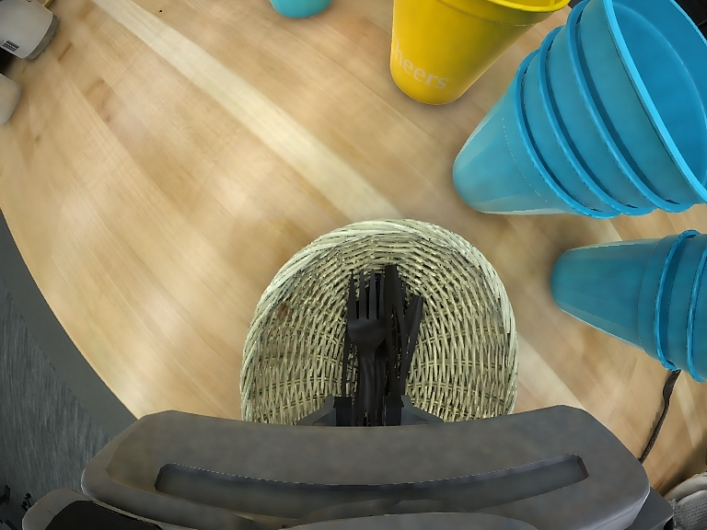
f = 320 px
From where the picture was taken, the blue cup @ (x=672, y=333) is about 9.0 centimeters away.
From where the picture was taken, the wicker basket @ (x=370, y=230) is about 15.4 centimeters away.
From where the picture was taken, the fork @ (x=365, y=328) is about 19.7 centimeters away.
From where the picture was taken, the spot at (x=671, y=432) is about 22.8 centimeters away.
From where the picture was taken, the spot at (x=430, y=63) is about 14.9 centimeters away.
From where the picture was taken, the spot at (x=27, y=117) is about 20.1 centimeters away.
